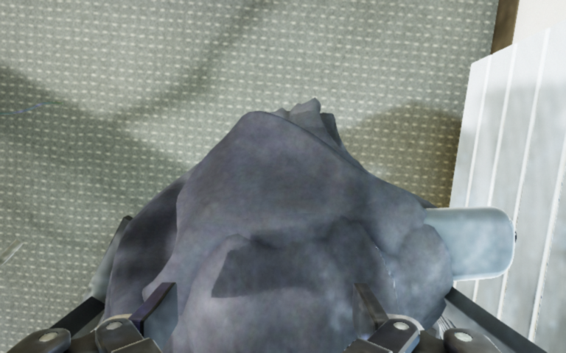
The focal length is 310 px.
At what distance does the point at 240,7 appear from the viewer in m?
0.88

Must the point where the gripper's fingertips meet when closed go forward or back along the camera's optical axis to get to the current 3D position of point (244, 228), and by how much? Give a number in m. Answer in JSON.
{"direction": "forward", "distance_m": 0.028}

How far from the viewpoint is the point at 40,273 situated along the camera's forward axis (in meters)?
0.97

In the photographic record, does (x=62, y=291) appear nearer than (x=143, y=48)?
No

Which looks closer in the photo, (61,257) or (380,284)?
(380,284)

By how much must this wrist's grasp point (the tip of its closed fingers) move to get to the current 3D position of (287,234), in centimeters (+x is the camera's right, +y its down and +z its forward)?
(1.2, -2.5, 2.5)

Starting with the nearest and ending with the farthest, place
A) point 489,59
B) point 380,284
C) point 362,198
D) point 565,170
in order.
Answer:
point 380,284, point 362,198, point 565,170, point 489,59

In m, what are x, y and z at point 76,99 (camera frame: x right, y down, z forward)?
(-0.612, -0.228, 0.919)

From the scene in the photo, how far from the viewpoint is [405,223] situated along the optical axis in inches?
8.16

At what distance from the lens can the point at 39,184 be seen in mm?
946

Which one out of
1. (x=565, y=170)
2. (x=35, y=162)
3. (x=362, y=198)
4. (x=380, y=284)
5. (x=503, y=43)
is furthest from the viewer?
(x=35, y=162)

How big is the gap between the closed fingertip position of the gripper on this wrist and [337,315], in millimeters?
48

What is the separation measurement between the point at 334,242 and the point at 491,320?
0.10 meters

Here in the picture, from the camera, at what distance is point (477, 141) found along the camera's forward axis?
68.2 cm

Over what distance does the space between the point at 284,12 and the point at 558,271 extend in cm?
84.1

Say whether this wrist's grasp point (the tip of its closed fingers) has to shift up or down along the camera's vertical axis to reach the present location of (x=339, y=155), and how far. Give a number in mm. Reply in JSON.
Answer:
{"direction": "up", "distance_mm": 76}

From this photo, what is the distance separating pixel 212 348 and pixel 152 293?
0.05 m

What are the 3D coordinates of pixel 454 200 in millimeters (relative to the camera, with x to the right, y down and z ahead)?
(411, 57, 745)

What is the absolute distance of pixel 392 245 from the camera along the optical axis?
0.664ft

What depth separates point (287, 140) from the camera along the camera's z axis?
24.1 centimetres

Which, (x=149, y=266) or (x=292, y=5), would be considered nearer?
(x=149, y=266)

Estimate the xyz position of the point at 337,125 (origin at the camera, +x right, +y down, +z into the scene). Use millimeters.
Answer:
(161, -150, 908)

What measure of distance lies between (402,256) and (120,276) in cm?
18.9

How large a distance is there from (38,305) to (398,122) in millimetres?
1249

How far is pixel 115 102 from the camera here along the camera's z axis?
917 mm

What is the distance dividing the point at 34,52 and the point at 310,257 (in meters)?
1.11

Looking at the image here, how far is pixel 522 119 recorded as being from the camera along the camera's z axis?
1.813 ft
